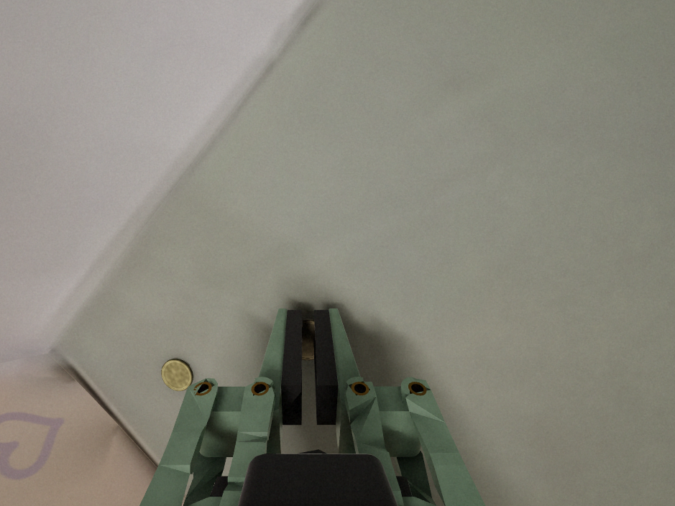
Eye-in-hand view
Q1. distance from camera to the spot at <435, 18> in mm? Write numbers in words.
A1. One hundred sixty-four millimetres

Q2. Quick one: depth of the spot at <360, 360> in mm? Write numbers in words.
A2. One hundred eighty-nine millimetres

Q3. I'm wondering how far the spot at <602, 240> is from the spot at <621, 202>. Use mm. Write numbers in words.
A3. Nineteen millimetres

Q4. distance from camera to the spot at <673, 229> in mm? Write numbers in words.
A4. One hundred seventy millimetres

Q5. How far from the camera would you say the spot at <473, 416> is in mm? Write numbers in words.
A5. One hundred eighty-eight millimetres

